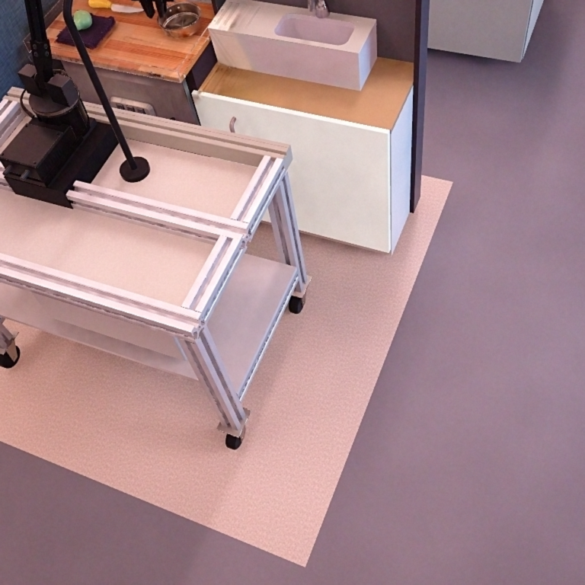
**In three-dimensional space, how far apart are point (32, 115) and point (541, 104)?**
1.39m.

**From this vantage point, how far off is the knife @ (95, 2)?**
1.63m.

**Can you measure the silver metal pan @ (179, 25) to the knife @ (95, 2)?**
0.23m.

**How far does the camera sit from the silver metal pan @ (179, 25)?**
1.57m.

